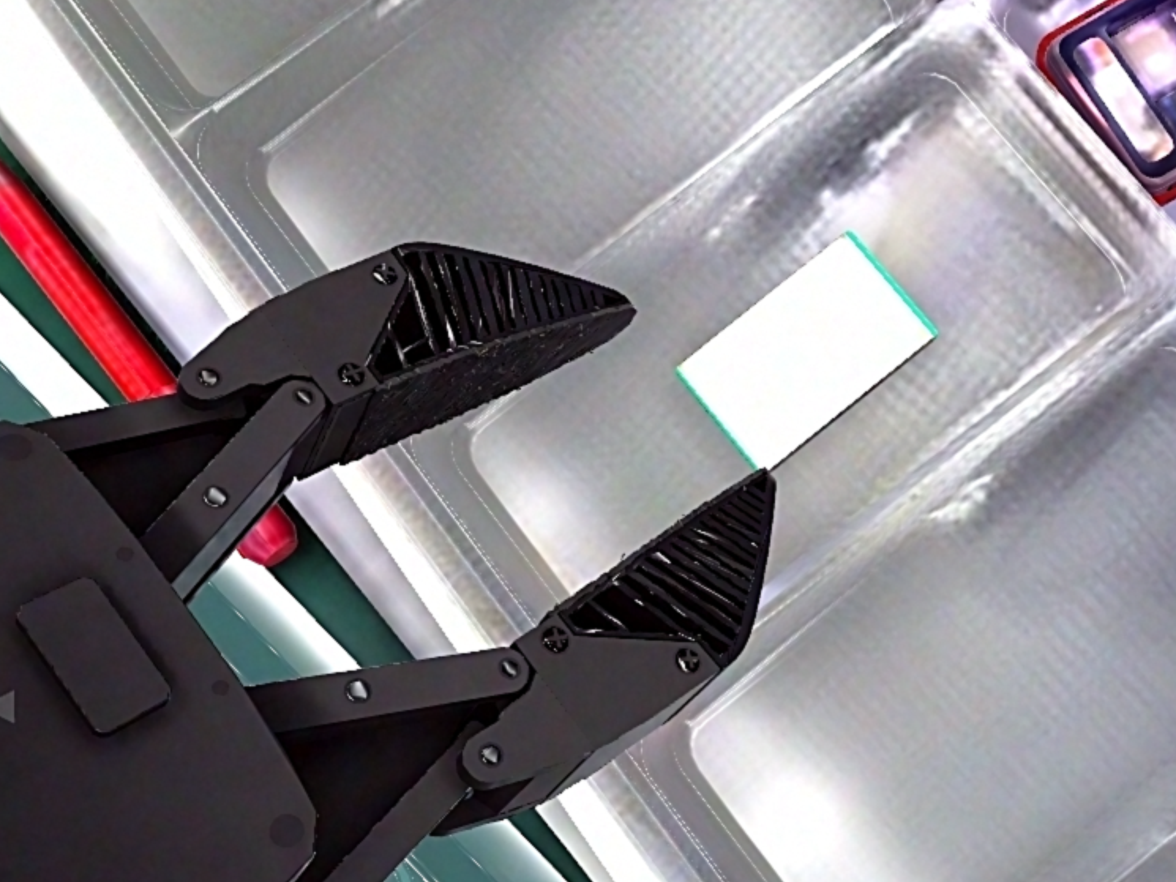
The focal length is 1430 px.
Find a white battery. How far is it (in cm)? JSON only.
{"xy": [824, 346], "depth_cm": 35.1}
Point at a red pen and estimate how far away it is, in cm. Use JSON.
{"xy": [52, 262], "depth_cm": 39.4}
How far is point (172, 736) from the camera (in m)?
0.191
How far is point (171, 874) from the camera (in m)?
0.182
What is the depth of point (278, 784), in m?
0.194
